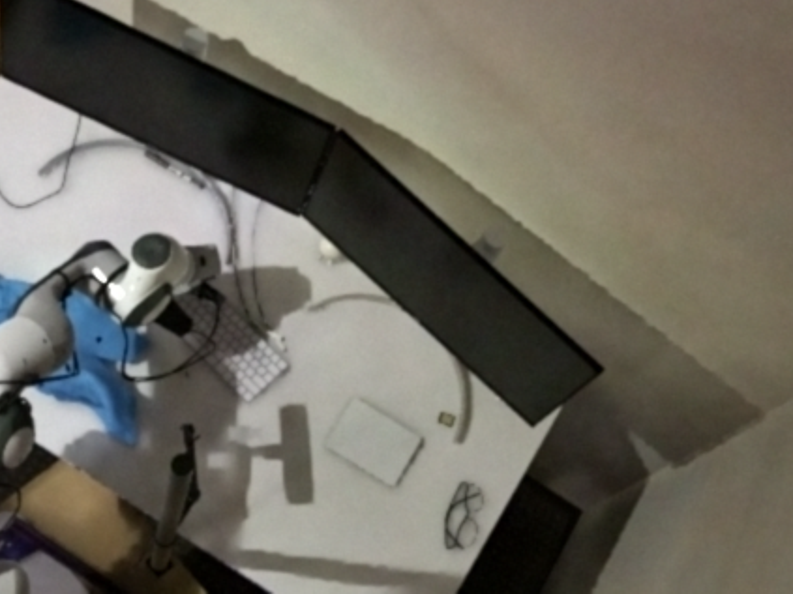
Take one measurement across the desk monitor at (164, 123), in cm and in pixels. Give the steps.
Physical size: about 61.7 cm
Edge pixels: (0, 45), (311, 193)
Size in pixels = sqrt((311 - 0)^2 + (193 - 45)^2) = 344 px
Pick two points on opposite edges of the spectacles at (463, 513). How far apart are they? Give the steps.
Physical size: about 12.6 cm
Edge pixels: (457, 545), (469, 483)
Size in pixels = sqrt((469 - 457)^2 + (545 - 483)^2) = 63 px
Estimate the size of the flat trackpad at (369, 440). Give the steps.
Physical size: about 15.8 cm
Edge pixels: (339, 421), (406, 463)
Size in pixels = sqrt((406 - 339)^2 + (463 - 421)^2) = 79 px
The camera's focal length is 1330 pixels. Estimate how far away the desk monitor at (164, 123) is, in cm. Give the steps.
Distance from the camera = focal length * physical size / size in pixels = 1330 * 61.7 / 344 = 238.5 cm
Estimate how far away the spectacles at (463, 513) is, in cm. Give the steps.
Distance from the camera = focal length * physical size / size in pixels = 1330 * 12.6 / 63 = 266.0 cm
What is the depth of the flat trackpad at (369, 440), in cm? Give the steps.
Distance from the camera = focal length * physical size / size in pixels = 1330 * 15.8 / 79 = 266.0 cm
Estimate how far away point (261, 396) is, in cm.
264.3
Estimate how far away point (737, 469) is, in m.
2.600
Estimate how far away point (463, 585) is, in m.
3.563
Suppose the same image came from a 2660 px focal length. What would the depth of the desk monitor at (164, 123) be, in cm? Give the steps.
Distance from the camera = focal length * physical size / size in pixels = 2660 * 61.7 / 344 = 477.1 cm
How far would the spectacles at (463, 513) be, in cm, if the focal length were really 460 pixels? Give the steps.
Distance from the camera = focal length * physical size / size in pixels = 460 * 12.6 / 63 = 92.0 cm
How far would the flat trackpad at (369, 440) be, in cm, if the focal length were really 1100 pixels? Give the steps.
Distance from the camera = focal length * physical size / size in pixels = 1100 * 15.8 / 79 = 220.0 cm
